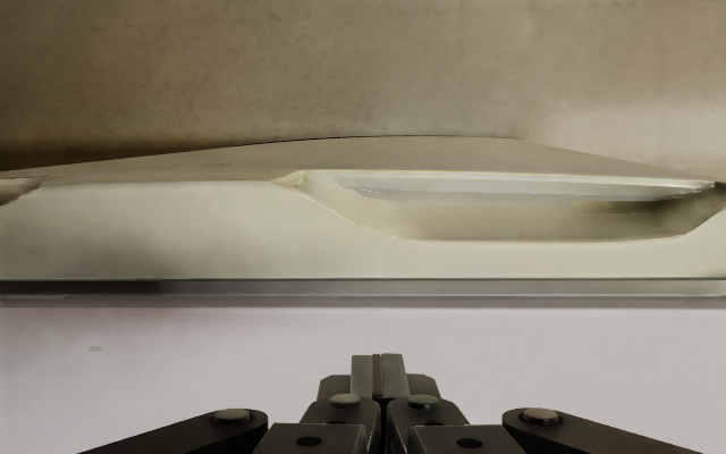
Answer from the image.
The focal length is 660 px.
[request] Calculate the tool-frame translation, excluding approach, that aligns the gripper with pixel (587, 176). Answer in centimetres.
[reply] 8.5 centimetres right and 5.3 centimetres up
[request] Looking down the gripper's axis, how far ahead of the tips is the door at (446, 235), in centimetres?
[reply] 10.4 centimetres
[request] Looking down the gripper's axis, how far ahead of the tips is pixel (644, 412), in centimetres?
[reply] 9.0 centimetres
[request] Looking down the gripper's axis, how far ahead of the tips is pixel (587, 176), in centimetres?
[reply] 10.8 centimetres
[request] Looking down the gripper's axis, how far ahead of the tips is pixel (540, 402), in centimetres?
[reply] 9.4 centimetres
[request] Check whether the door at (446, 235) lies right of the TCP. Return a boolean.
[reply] True
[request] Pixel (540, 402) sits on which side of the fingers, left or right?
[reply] Right
